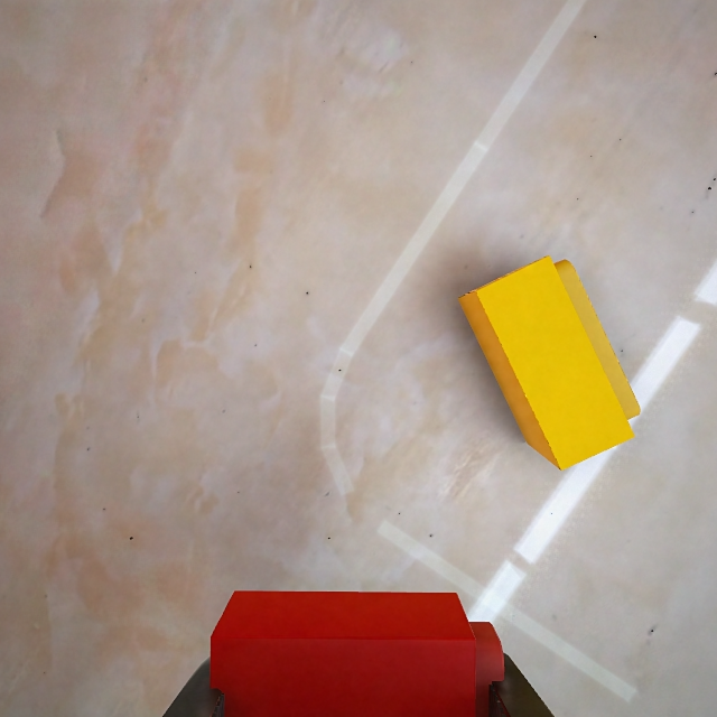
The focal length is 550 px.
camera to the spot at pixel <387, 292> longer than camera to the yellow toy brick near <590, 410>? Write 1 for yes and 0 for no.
1
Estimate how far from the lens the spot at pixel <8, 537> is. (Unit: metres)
0.17 m
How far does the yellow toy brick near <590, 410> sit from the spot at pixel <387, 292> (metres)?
0.07 m
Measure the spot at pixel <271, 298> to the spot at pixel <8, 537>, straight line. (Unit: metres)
0.11 m
